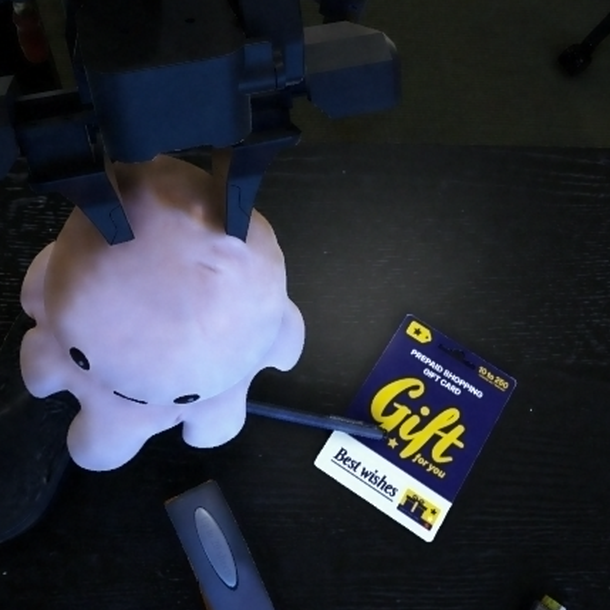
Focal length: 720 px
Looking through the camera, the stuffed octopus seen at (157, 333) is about 0.298m away.
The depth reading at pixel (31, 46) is 0.719m.
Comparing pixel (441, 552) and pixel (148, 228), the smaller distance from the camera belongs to pixel (148, 228).
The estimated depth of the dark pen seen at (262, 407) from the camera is 0.488m.
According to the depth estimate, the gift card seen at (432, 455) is 0.499m from the camera.
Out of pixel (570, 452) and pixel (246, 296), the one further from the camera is pixel (570, 452).
